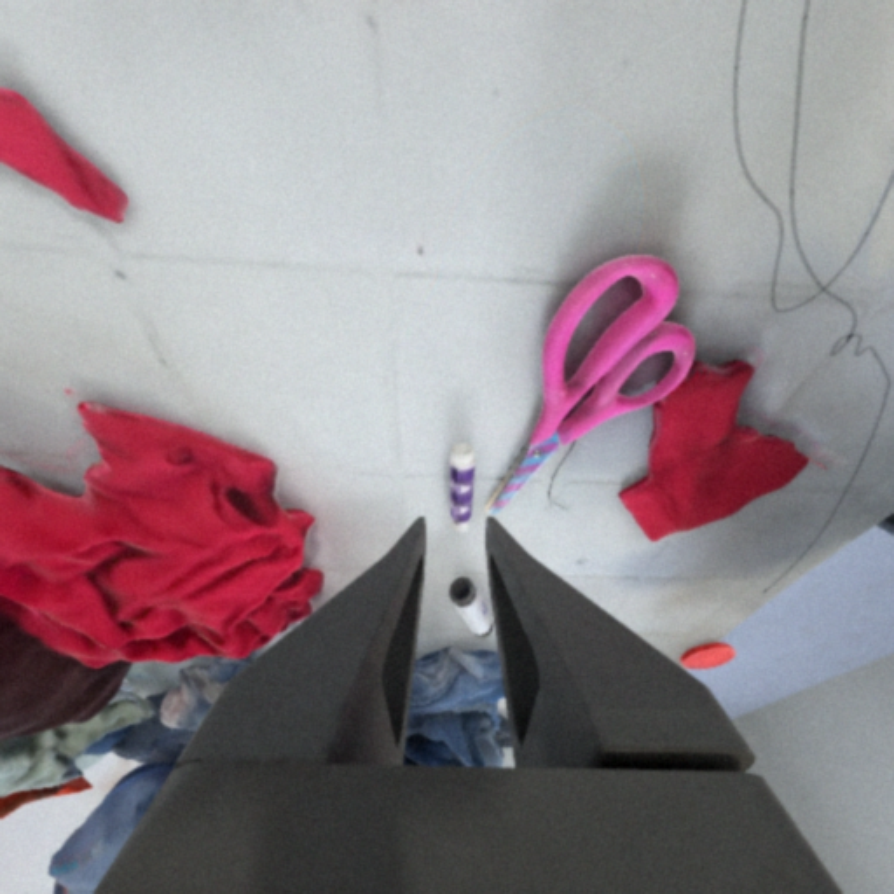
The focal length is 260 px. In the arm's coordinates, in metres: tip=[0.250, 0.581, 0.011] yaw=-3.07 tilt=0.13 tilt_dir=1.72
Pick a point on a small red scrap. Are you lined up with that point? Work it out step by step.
Small red scrap: pixel (88, 185)
Spot straight below the gripper: (454, 485)
Error right in the picture ≈ -0.109 m
Error up in the picture ≈ 0.114 m
Picture right, in the arm's axes = (cos(yaw), sin(yaw)) = (cos(-3.07), sin(-3.07)) = (-0.997, -0.072)
Picture up, in the arm's axes = (-sin(yaw), cos(yaw)) = (0.072, -0.997)
Move = error right · picture right + error up · picture up = -0.109 · (-0.997, -0.072) + 0.114 · (0.072, -0.997) = (0.117, -0.106) m
Target = tip + move = (0.250, 0.581) + (0.117, -0.106) = (0.367, 0.475) m
Distance to move = √(0.117² + (-0.106)²) = 0.158 m
Lined up (within 0.02 m)? 0.158 ≥ 0.02, so no
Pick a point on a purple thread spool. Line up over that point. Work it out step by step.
Purple thread spool: pixel (465, 491)
Spot straight below the gripper: (454, 485)
Error right in the picture ≈ 0.006 m
Error up in the picture ≈ -0.003 m
Picture right, in the arm's axes = (cos(yaw), sin(yaw)) = (cos(-3.07), sin(-3.07)) = (-0.997, -0.072)
Picture up, in the arm's axes = (-sin(yaw), cos(yaw)) = (0.072, -0.997)
Move = error right · picture right + error up · picture up = 0.006 · (-0.997, -0.072) + (-0.003) · (0.072, -0.997) = (-0.006, 0.003) m
Target = tip + move = (0.250, 0.581) + (-0.006, 0.003) = (0.244, 0.584) m
Distance to move = √((-0.006)² + 0.003²) = 0.007 m
Already lined up (within 0.02 m)? 0.007 < 0.02, so yes
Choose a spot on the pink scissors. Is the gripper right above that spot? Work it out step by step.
Pink scissors: pixel (608, 372)
Spot straight below the gripper: (454, 485)
Error right in the picture ≈ 0.062 m
Error up in the picture ≈ 0.058 m
Picture right, in the arm's axes = (cos(yaw), sin(yaw)) = (cos(-3.07), sin(-3.07)) = (-0.997, -0.072)
Picture up, in the arm's axes = (-sin(yaw), cos(yaw)) = (0.072, -0.997)
Move = error right · picture right + error up · picture up = 0.062 · (-0.997, -0.072) + 0.058 · (0.072, -0.997) = (-0.058, -0.062) m
Target = tip + move = (0.250, 0.581) + (-0.058, -0.062) = (0.192, 0.519) m
Distance to move = √((-0.058)² + (-0.062)²) = 0.085 m
Lined up (within 0.02 m)? 0.085 ≥ 0.02, so no
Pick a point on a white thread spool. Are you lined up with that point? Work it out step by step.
White thread spool: pixel (472, 612)
Spot straight below the gripper: (454, 485)
Error right in the picture ≈ 0.014 m
Error up in the picture ≈ -0.116 m
Picture right, in the arm's axes = (cos(yaw), sin(yaw)) = (cos(-3.07), sin(-3.07)) = (-0.997, -0.072)
Picture up, in the arm's axes = (-sin(yaw), cos(yaw)) = (0.072, -0.997)
Move = error right · picture right + error up · picture up = 0.014 · (-0.997, -0.072) + (-0.116) · (0.072, -0.997) = (-0.022, 0.115) m
Target = tip + move = (0.250, 0.581) + (-0.022, 0.115) = (0.228, 0.696) m
Distance to move = √((-0.022)² + 0.115²) = 0.117 m
Lined up (within 0.02 m)? 0.117 ≥ 0.02, so no
